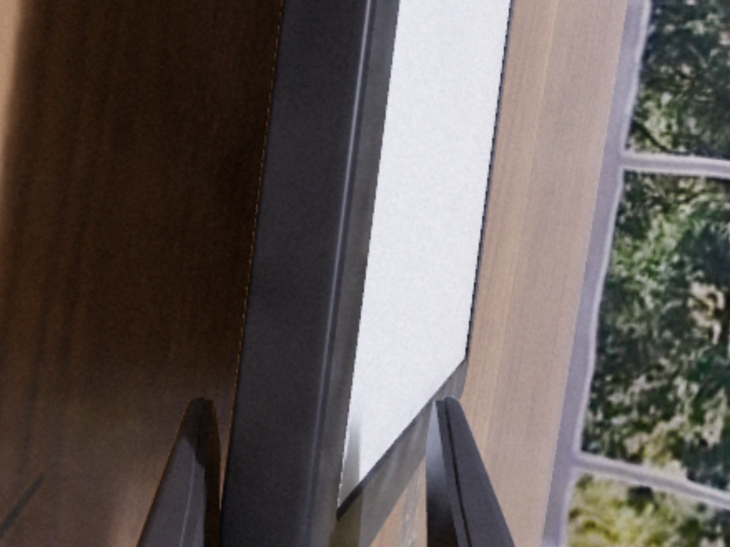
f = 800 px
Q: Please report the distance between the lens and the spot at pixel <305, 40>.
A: ~8.5 centimetres
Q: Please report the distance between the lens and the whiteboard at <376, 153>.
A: ~9.4 centimetres
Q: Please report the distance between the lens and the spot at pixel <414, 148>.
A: ~12.6 centimetres
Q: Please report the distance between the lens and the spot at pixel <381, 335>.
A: ~11.9 centimetres
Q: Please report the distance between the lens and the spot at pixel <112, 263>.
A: ~14.7 centimetres
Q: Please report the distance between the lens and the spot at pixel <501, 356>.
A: ~39.3 centimetres
